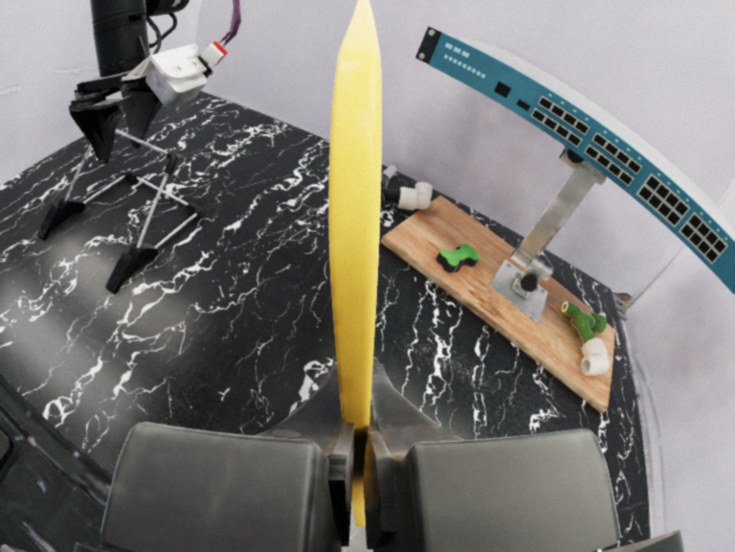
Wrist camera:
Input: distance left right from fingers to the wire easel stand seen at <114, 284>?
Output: left: 27.6 cm
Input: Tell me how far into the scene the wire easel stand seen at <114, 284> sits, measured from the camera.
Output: around 35.4 cm
